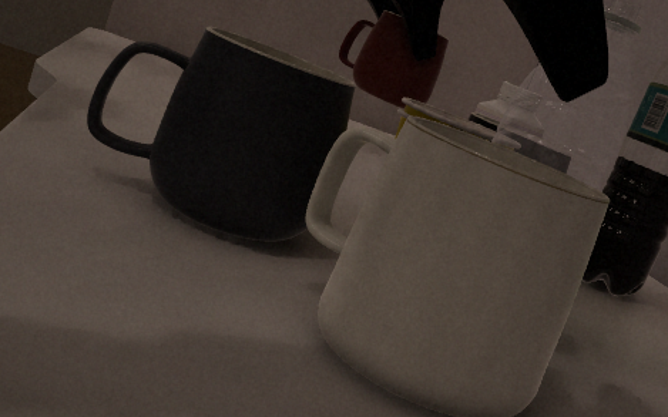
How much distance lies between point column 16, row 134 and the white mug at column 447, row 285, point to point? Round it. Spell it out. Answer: Twenty-six centimetres
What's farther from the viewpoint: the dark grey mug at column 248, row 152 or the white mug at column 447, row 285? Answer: The dark grey mug
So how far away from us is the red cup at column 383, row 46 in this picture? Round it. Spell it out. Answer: Eighty-one centimetres
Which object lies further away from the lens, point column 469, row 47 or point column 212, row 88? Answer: Point column 469, row 47
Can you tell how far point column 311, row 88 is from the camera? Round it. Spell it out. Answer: Thirty-six centimetres
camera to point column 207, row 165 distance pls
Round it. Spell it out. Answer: Thirty-six centimetres
